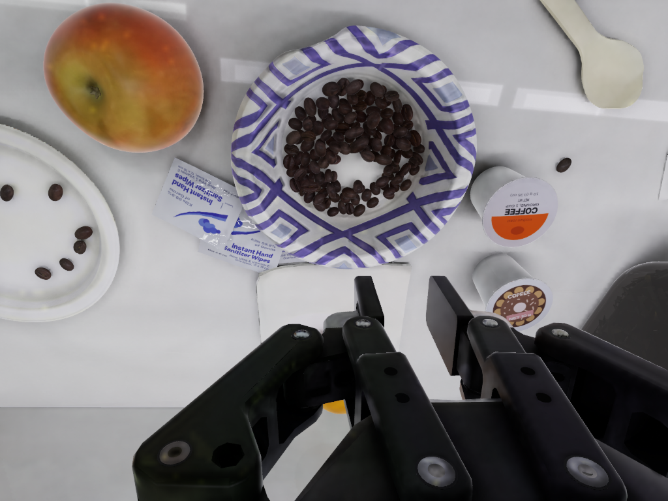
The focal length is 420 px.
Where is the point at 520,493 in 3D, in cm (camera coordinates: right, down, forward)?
(3.2, 4.2, 7.2)

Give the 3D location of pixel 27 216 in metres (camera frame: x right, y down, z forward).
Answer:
(-0.216, -0.024, 0.293)

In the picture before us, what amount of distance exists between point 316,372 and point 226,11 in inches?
8.76

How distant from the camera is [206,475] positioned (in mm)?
73

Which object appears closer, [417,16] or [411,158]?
[417,16]

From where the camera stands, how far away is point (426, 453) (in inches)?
2.85

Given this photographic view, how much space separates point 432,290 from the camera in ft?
0.536

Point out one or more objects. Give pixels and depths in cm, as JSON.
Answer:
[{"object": "blue patterned bowl", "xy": [364, 226], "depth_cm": 30.6}, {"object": "red apple", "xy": [98, 50], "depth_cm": 19.1}, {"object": "cream spoon", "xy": [608, 78], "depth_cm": 27.7}, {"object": "coffee pod", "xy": [529, 301], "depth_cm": 30.7}, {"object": "sanitizer wipe packets", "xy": [207, 216], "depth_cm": 30.0}]

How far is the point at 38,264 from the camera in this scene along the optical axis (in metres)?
0.313

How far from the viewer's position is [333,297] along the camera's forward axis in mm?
349

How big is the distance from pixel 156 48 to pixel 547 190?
23.9 cm

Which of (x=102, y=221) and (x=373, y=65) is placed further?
(x=102, y=221)

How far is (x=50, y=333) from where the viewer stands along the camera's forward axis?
0.347 m

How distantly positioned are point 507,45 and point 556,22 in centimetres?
3.2

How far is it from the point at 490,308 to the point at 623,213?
0.139m

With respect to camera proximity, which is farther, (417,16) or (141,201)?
(141,201)

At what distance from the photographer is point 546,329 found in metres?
0.121

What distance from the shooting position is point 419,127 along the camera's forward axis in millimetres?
281
